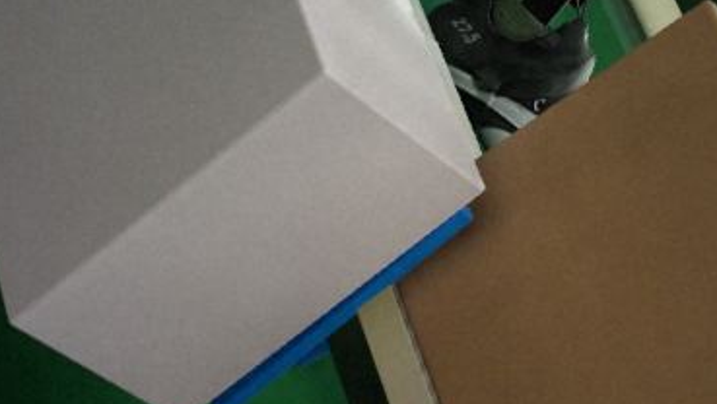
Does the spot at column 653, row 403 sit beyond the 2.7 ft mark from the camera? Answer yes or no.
yes

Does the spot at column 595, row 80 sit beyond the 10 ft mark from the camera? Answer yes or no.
no

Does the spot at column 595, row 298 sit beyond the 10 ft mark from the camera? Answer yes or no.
no

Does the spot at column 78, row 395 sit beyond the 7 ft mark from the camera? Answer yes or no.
yes

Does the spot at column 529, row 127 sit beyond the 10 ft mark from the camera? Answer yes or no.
no

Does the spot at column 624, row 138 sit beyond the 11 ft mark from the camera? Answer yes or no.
no

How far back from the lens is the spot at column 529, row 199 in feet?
6.3 ft

